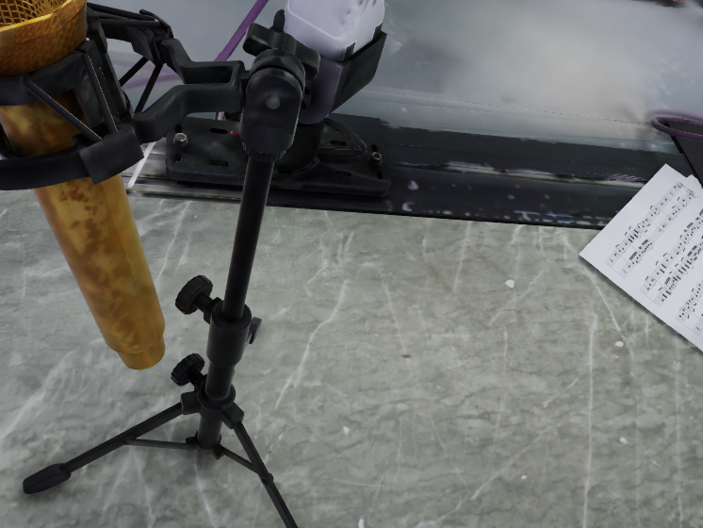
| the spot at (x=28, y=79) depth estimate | 23.2 cm |
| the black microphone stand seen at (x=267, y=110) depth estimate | 25.5 cm |
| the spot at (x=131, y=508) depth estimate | 44.9 cm |
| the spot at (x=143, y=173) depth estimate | 62.3 cm |
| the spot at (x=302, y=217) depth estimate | 63.6 cm |
